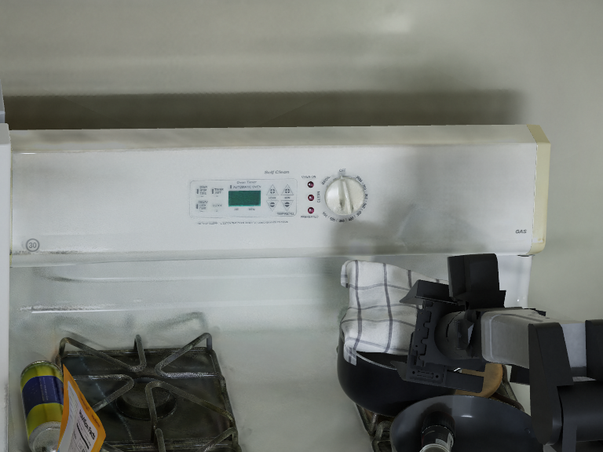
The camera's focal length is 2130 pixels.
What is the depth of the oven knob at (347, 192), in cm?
287.6
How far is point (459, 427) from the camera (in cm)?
272.4
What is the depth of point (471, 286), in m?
2.461
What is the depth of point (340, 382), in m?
2.759
